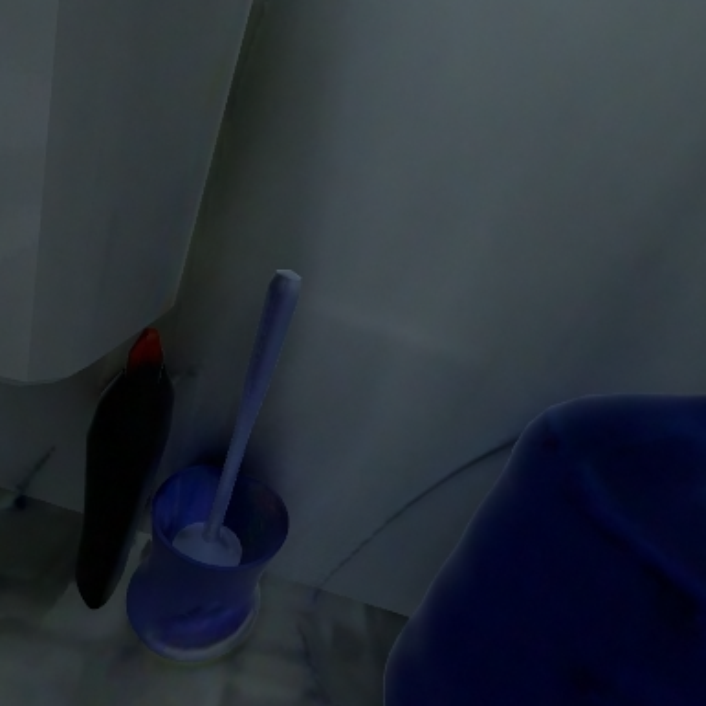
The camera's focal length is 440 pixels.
Query: Give your best guess for how wide the cleaner bottle at column 142, row 415 is.
A. 62 mm B. 251 mm C. 125 mm
Result: A. 62 mm
Query: So how far away from us is the toilet brush at column 270, row 334 in this picture?
A. 169 mm B. 346 mm C. 40 mm D. 83 mm
Result: B. 346 mm
Query: Distance from the cleaner bottle at column 142, row 415 to the toilet brush at column 270, row 334?
A. 447 mm B. 140 mm C. 250 mm D. 798 mm
Result: B. 140 mm
